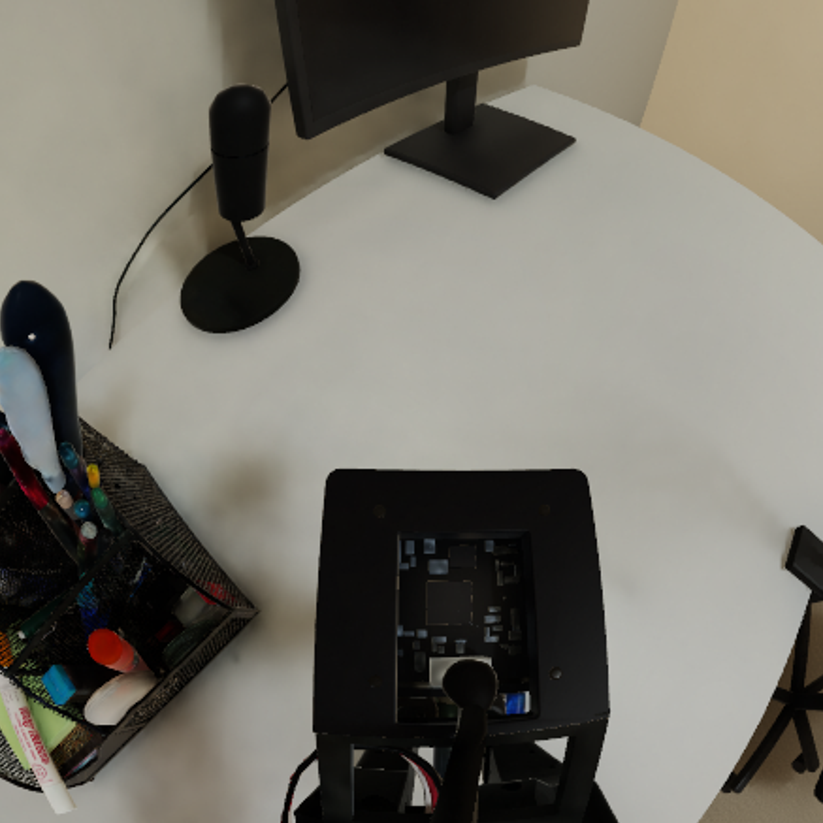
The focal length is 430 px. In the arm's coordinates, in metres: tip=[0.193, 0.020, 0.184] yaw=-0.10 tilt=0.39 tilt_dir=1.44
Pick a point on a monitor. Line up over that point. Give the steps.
Monitor: at (400, 31)
Going straight down, the gripper lands at: (422, 668)
Gap right in the picture: about -0.021 m
Gap up in the picture: about 0.424 m
Picture right, in the arm's axes = (cos(yaw), sin(yaw)) = (cos(-0.10), sin(-0.10)) = (0.995, -0.100)
Picture up, in the arm's axes = (-sin(yaw), cos(yaw)) = (0.100, 0.995)
Move = gap right * picture right + gap up * picture up = -0.021 * (0.995, -0.100) + 0.424 * (0.100, 0.995) = (0.022, 0.424) m
New position = tip + move = (0.193, 0.020) + (0.022, 0.424) = (0.215, 0.444) m
Distance to move = sqrt(0.022^2 + 0.424^2) = 0.425 m
Lined up already (within 0.02 m)? 0.425 >= 0.02, so no
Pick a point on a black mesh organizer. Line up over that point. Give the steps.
Black mesh organizer: at (191, 556)
Going straight down, the gripper lands at: (422, 668)
Gap right in the picture: about -0.129 m
Gap up in the picture: about 0.054 m
Picture right, in the arm's axes = (cos(yaw), sin(yaw)) = (cos(-0.10), sin(-0.10)) = (0.995, -0.100)
Picture up, in the arm's axes = (-sin(yaw), cos(yaw)) = (0.100, 0.995)
Move = gap right * picture right + gap up * picture up = -0.129 * (0.995, -0.100) + 0.054 * (0.100, 0.995) = (-0.123, 0.067) m
New position = tip + move = (0.193, 0.020) + (-0.123, 0.067) = (0.070, 0.087) m
Distance to move = sqrt((-0.123)^2 + 0.067^2) = 0.140 m
Lined up already (within 0.02 m)? 0.140 >= 0.02, so no
